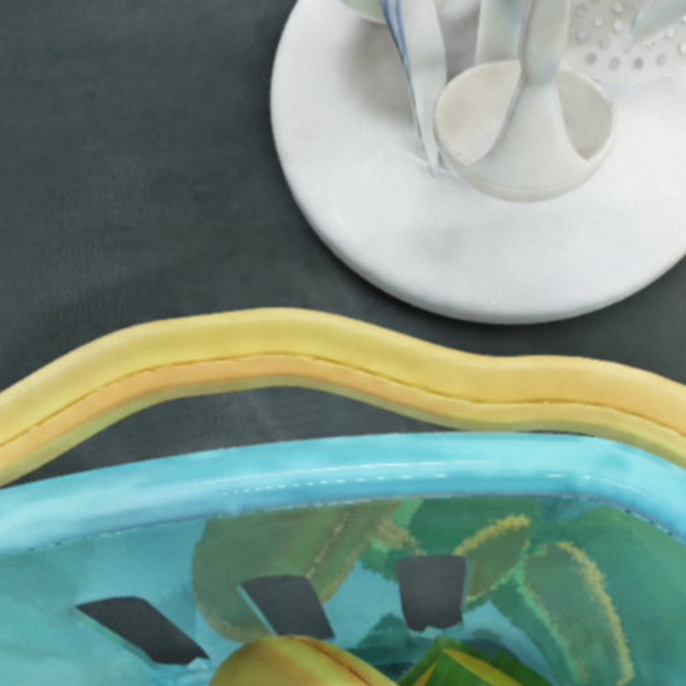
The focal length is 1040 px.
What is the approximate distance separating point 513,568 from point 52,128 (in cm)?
20.3

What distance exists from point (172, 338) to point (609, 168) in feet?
0.550

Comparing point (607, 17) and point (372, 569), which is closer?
point (372, 569)

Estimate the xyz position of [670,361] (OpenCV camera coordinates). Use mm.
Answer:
(92, 5, 290)

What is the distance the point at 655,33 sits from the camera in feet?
0.726

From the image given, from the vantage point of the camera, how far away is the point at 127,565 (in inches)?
7.00

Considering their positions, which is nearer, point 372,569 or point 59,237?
point 372,569

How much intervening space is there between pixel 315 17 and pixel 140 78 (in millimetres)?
58

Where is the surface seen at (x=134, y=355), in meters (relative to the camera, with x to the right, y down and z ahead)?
(-0.033, 0.002, 0.167)

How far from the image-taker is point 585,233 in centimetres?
28.7

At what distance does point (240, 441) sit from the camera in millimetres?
293

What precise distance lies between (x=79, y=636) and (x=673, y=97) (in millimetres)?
213

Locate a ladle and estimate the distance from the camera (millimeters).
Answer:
[543, 146], 233 millimeters

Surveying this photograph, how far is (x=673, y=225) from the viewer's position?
28.7 centimetres

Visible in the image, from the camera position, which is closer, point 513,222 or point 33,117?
point 513,222

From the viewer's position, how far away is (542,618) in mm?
232

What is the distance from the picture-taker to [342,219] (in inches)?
11.59

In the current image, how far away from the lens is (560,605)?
0.218 m
